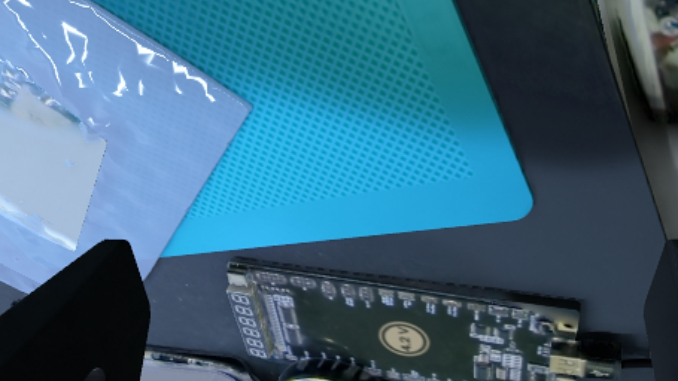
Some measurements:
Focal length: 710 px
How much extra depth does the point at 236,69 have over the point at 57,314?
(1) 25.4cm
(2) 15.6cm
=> 2
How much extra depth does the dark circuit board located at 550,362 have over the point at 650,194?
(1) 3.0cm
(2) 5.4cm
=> 2
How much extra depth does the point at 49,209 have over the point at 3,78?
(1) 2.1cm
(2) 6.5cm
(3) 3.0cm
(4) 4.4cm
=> 4
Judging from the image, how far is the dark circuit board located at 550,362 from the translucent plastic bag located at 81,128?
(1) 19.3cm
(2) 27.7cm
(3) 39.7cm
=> 1
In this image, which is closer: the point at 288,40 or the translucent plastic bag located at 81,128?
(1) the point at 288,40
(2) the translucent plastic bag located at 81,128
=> 1
